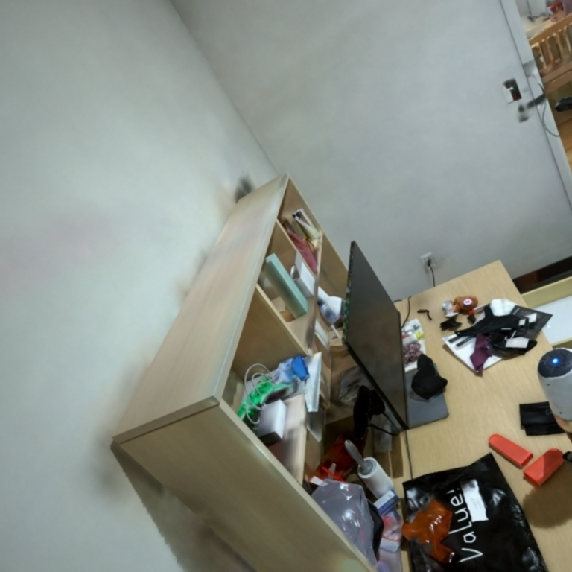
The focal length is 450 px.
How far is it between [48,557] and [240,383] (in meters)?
0.632

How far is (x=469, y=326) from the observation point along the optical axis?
5.428ft

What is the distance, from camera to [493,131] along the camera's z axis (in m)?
2.301

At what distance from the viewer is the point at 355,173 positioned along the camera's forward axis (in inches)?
98.07

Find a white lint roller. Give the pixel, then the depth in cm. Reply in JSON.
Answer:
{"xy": [377, 478], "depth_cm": 123.7}

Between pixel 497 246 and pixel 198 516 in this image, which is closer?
pixel 198 516

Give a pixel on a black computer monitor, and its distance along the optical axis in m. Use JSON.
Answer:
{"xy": [375, 309], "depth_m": 1.422}

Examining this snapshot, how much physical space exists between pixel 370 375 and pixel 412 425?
0.411m

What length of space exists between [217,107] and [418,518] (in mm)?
1841

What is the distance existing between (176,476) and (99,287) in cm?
42.5

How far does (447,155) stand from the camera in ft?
7.832

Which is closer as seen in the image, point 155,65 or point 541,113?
point 155,65

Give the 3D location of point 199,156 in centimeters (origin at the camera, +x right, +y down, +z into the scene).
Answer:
(-32.7, -49.1, 171.1)

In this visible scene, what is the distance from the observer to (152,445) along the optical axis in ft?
2.693

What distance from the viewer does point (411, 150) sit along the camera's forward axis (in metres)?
2.395

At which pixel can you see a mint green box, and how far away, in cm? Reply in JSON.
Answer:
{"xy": [299, 307], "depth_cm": 135.6}

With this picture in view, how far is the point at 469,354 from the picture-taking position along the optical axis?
152.8 cm

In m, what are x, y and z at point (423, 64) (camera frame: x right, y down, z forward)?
(0.664, -1.071, 2.176)

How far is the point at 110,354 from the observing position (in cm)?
92.5

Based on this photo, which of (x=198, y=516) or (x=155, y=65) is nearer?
(x=198, y=516)

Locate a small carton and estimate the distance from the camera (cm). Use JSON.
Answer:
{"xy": [276, 421], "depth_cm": 99.4}
